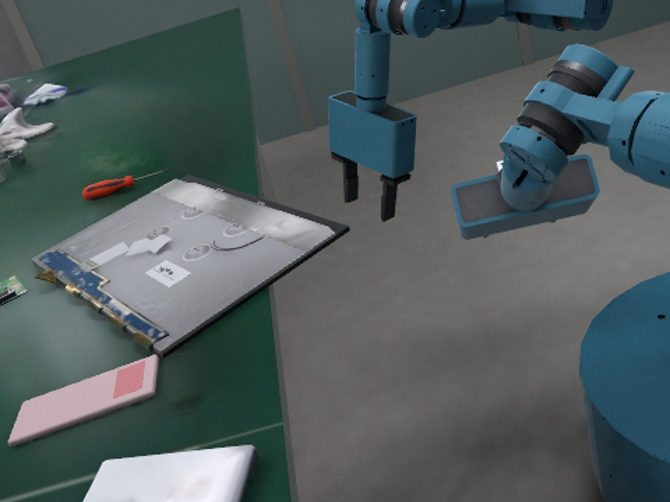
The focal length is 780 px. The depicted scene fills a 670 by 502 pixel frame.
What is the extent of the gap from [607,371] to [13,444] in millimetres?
934

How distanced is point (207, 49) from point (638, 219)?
127.2cm

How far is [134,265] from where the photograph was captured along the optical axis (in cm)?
102.6

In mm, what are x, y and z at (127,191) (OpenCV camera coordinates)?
(-347, -99, 1301)

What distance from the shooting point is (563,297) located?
197.6 cm

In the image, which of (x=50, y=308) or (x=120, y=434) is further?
(x=50, y=308)

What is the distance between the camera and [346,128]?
3.724ft

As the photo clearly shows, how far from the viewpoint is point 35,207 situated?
135.5 cm

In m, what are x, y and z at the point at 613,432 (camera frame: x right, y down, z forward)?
(0.424, 0.278, 1.198)

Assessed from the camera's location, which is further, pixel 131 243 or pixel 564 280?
pixel 564 280

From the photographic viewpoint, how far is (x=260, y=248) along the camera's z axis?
0.97m

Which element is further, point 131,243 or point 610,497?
point 610,497

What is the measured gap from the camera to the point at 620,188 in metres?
2.36

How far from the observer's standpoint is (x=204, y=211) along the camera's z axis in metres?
1.12

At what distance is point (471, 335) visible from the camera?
1942 mm

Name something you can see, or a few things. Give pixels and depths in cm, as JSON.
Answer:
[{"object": "pink rectangular block", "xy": [81, 396], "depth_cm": 79.9}, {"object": "silver lcd panel", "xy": [198, 239], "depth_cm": 104.4}]

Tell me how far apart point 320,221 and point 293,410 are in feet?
3.17

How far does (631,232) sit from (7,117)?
164.1cm
